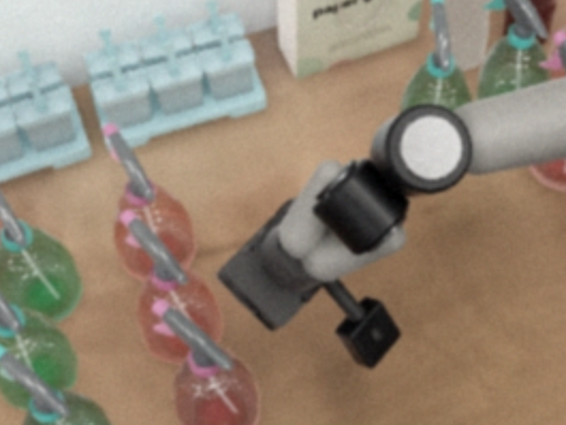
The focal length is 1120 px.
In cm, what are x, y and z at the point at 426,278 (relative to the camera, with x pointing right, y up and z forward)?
(15.9, -7.4, 124.2)

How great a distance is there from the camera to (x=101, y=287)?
1.267m

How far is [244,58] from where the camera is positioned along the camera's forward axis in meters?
1.335

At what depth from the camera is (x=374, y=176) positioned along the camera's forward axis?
0.812 metres

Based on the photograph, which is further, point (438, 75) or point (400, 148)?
point (438, 75)

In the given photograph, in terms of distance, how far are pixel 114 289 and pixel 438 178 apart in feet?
1.892

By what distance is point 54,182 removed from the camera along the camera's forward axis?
4.429 feet

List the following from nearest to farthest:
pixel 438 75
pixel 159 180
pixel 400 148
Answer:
pixel 400 148, pixel 438 75, pixel 159 180

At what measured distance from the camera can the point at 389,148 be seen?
782 millimetres

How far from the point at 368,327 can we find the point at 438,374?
305 millimetres

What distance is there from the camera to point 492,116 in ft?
2.615

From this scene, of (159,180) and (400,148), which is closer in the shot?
(400,148)

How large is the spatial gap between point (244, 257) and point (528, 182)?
51.9cm

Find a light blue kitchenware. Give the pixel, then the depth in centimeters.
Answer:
(28, 114), 131.1 centimeters

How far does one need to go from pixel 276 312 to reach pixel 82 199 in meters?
0.504

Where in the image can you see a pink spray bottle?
[208, 417]

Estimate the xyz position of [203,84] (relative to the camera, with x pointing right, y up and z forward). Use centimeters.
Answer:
(-9.7, 15.8, 138.9)

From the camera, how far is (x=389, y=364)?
3.903 feet

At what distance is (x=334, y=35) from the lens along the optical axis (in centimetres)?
134.1
